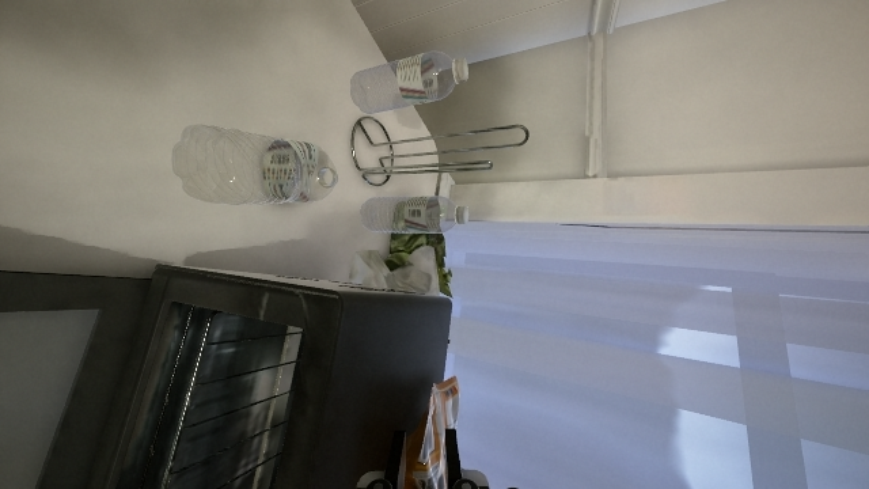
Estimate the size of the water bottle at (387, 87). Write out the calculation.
True size ≈ 17.1 cm
Opposite edges: (351, 97), (453, 70)
Apparent size = √((453 - 351)² + (97 - 70)²) = 106 px
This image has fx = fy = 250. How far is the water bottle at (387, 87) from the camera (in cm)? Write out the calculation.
Distance = focal length × true size / apparent size = 250 × 17.1 / 106 = 40.3 cm
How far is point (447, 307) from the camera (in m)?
0.32
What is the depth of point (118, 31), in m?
0.20
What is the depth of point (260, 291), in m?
0.17
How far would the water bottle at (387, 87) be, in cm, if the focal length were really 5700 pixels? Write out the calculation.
Distance = focal length × true size / apparent size = 5700 × 17.1 / 106 = 919.5 cm
